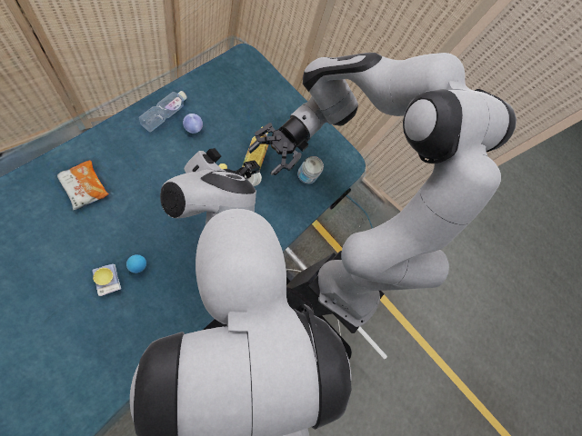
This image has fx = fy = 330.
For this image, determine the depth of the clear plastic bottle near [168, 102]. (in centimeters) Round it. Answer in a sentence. From where the picture was taken, the clear plastic bottle near [168, 102] is about 108 cm away.
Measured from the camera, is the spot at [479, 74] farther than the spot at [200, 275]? yes
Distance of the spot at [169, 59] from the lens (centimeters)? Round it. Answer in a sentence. From the viewpoint of this photo, the spot at [169, 59] is 154 cm away.
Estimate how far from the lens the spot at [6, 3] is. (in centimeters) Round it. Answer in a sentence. In this image, the depth of the spot at [6, 3] is roughly 106 cm.
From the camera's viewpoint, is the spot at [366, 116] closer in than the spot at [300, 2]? no
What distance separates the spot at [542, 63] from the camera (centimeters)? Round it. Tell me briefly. The spot at [542, 63] sits 111 cm from the camera.
